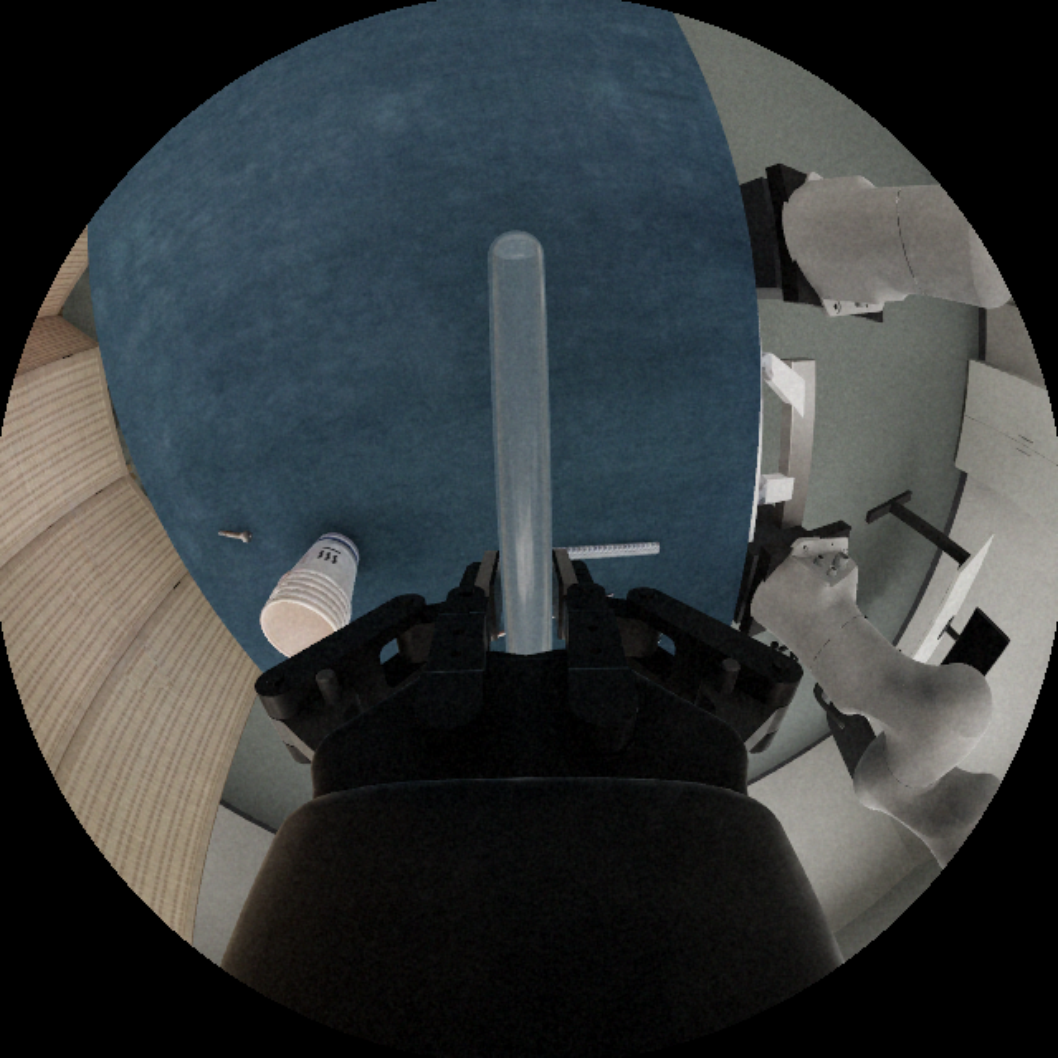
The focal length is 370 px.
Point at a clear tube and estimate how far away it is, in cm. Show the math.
Location: (511, 432)
Opposite edges: (494, 443), (550, 441)
Size in the image = √((550 - 494)² + (443 - 441)²) = 56 px
True size ≈ 2.0 cm
Depth = focal length · true size / size in the image = 370 · 2.0 / 56 = 13.2 cm
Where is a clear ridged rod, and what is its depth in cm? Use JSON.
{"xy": [590, 549], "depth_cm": 39.4}
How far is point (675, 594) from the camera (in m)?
0.467
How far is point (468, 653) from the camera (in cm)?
7.5
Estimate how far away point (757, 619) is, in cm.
48.6
